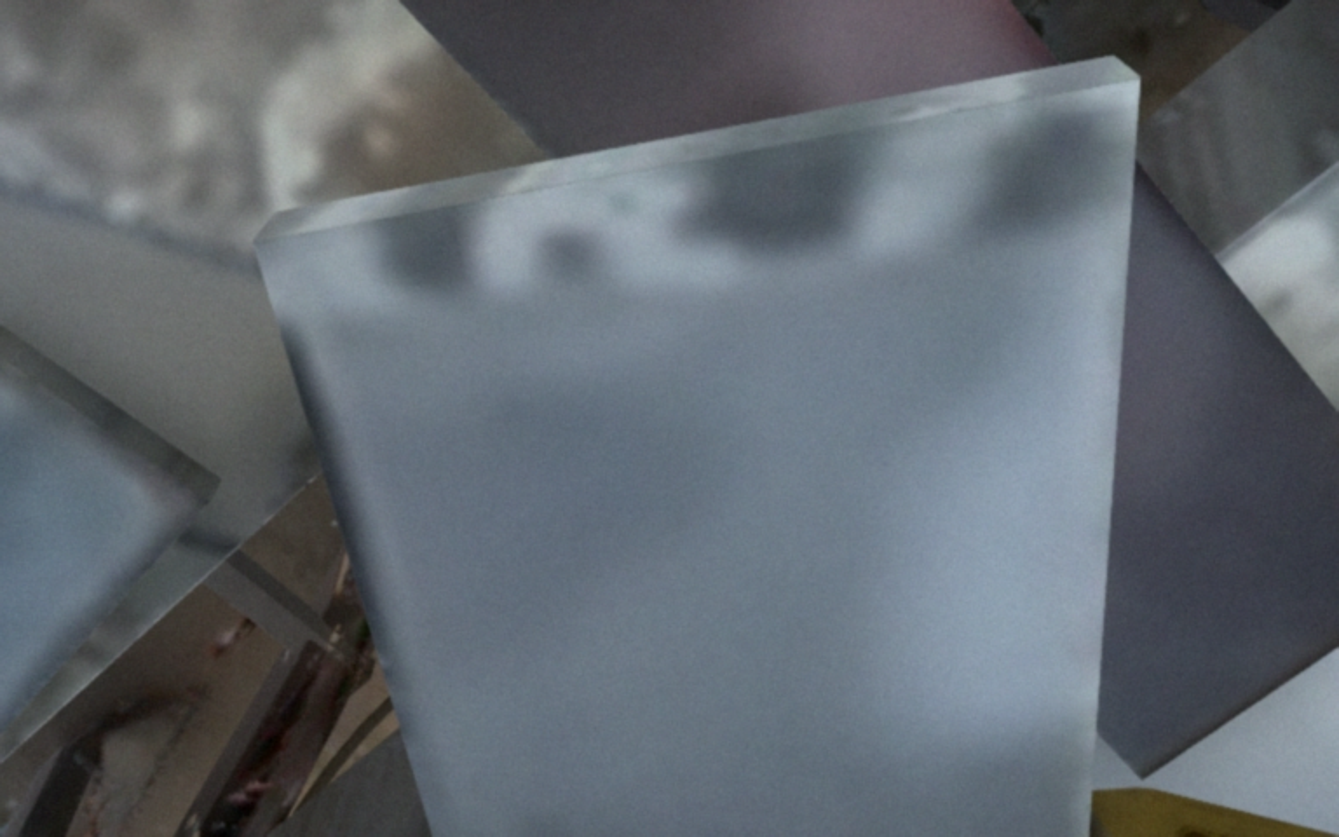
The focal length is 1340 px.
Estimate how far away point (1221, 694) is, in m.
0.150
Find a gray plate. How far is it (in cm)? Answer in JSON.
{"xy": [884, 346], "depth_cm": 6.8}
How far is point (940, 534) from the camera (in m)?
0.074
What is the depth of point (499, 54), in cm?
11.7
